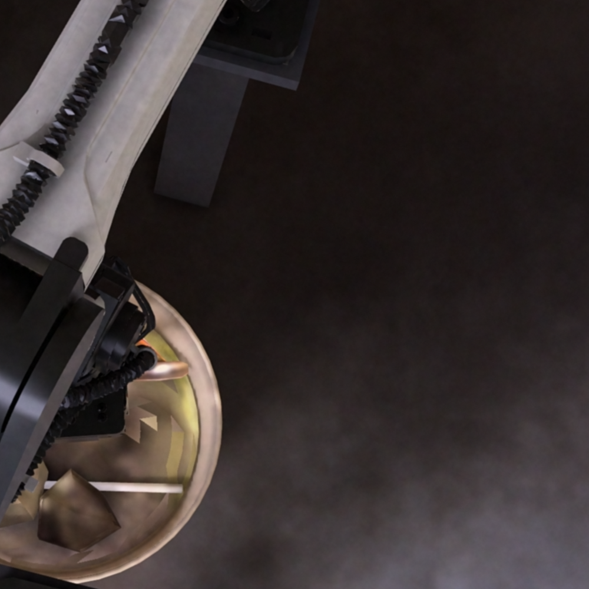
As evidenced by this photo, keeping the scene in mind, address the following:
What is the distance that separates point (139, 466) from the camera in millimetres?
1258

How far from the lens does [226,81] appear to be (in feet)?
3.762

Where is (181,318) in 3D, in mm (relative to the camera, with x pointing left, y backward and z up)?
(75, -1245, -16)

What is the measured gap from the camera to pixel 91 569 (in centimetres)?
123.1

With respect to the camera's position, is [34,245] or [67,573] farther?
[67,573]

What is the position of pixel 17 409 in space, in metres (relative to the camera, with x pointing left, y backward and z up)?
(0.105, -0.717, -0.044)

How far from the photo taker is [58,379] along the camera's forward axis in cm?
71.2

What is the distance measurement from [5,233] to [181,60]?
104 millimetres

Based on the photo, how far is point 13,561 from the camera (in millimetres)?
1234

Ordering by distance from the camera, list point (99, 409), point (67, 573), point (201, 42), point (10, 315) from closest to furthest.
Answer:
point (10, 315), point (201, 42), point (99, 409), point (67, 573)

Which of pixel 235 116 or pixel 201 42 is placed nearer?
pixel 201 42

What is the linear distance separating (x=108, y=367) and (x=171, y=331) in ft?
0.853

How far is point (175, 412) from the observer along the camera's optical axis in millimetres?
1273

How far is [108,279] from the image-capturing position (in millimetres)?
979

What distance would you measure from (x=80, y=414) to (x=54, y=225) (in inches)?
16.70

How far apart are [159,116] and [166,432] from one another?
517 mm

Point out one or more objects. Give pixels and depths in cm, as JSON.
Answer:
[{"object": "dark food scrap", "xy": [69, 505], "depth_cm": 123.7}]

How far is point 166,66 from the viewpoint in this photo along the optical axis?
74.5cm
